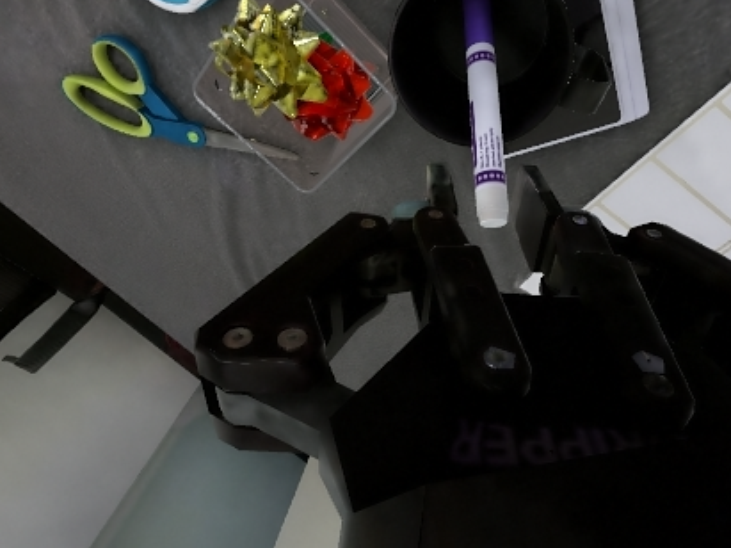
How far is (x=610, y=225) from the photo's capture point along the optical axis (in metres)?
0.348

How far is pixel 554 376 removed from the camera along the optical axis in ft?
0.261

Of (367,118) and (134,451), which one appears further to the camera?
(134,451)

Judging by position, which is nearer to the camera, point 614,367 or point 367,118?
point 614,367

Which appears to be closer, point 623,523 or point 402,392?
point 623,523

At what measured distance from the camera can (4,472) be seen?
1452mm

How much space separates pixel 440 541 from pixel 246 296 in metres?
0.064

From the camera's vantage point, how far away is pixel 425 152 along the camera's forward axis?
36.1cm

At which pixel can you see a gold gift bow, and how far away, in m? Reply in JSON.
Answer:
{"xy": [251, 52], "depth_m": 0.250}

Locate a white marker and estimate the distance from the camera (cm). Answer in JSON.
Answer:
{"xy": [493, 145], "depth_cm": 20.2}

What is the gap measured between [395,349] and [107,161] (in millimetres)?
351

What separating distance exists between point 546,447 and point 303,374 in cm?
4.2

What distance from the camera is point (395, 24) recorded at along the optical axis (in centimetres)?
19.6

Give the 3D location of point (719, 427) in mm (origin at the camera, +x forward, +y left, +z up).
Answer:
(70, -58, -25)

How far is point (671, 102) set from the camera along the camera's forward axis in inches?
11.15

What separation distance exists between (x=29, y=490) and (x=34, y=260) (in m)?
0.786

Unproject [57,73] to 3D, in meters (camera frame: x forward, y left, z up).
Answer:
(0.419, 0.261, 0.177)

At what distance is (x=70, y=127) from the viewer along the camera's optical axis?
0.454 meters

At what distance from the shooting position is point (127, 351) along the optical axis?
5.901ft
